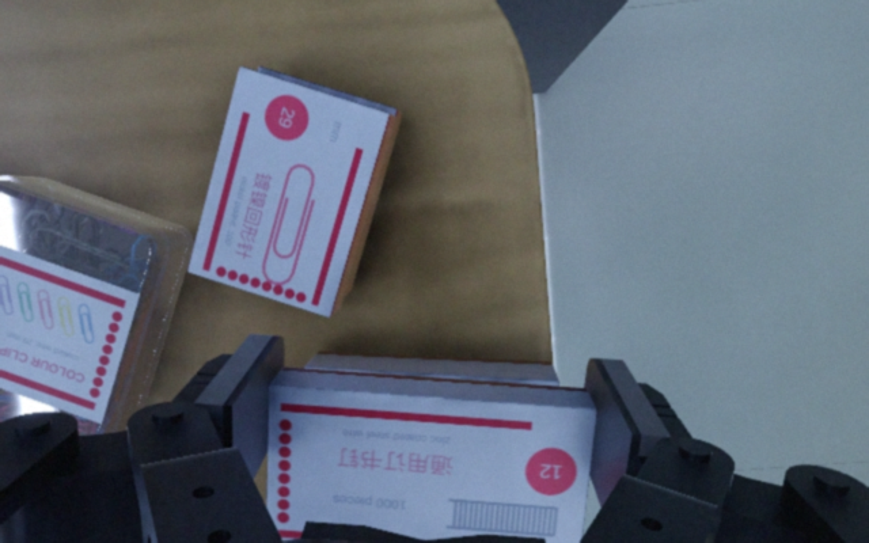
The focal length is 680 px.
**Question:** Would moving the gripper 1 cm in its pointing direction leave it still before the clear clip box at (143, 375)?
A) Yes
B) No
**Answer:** A) Yes

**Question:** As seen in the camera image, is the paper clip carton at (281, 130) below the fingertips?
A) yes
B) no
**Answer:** B) no

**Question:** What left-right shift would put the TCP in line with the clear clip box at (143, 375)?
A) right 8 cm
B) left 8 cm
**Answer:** B) left 8 cm

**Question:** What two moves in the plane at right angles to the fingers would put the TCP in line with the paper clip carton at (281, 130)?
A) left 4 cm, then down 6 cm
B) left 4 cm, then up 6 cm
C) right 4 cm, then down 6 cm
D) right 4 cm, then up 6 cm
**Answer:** B) left 4 cm, then up 6 cm

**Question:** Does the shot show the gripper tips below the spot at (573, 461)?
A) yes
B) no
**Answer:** B) no

